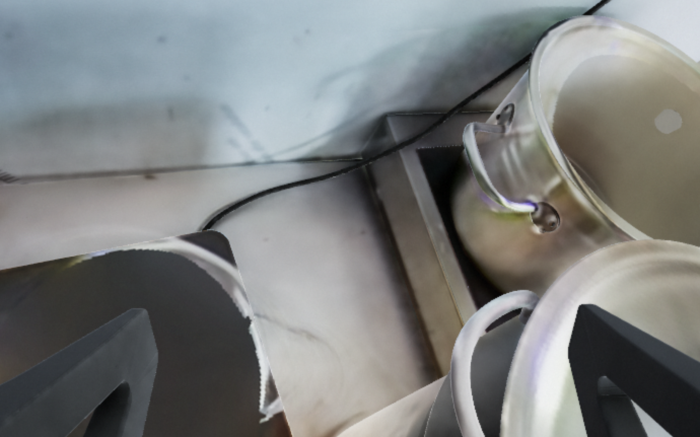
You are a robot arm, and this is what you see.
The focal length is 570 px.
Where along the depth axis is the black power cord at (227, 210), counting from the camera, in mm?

about 750 mm

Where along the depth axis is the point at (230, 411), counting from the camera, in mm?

about 591 mm

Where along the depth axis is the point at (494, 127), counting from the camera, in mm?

about 606 mm

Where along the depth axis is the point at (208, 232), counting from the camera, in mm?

about 672 mm

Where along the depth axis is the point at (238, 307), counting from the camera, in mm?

about 644 mm

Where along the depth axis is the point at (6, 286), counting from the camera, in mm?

about 574 mm

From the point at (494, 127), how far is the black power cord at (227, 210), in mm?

about 355 mm

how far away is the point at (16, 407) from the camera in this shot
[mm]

about 75 mm

